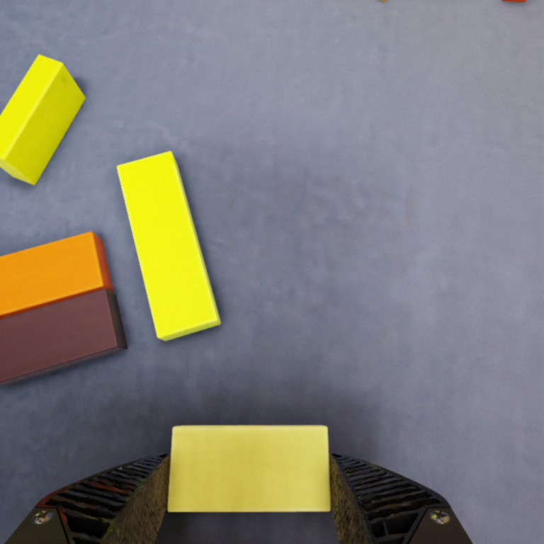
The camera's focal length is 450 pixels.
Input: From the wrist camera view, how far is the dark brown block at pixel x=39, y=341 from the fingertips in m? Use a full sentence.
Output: The gap from the gripper tips to the dark brown block at pixel x=39, y=341 is around 0.109m.
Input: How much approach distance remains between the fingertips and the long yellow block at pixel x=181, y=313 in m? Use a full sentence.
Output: To be level with the long yellow block at pixel x=181, y=313, the gripper must still advance 0.032m.
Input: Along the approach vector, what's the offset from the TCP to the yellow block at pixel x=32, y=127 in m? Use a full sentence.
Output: Moving straight along its axis, the tool tip reaches the level of the yellow block at pixel x=32, y=127 after 0.053m.
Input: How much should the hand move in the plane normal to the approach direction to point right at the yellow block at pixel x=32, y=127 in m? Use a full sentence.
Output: To aim the arm at the yellow block at pixel x=32, y=127, jog it 0.109m to the left and 0.140m up.
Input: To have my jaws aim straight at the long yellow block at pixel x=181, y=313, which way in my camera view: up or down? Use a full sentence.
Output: To line up on the long yellow block at pixel x=181, y=313, the camera view shows the gripper should go up.
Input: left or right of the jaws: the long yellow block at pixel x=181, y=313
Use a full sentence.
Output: Horizontally, the long yellow block at pixel x=181, y=313 is offset from the gripper to the left.
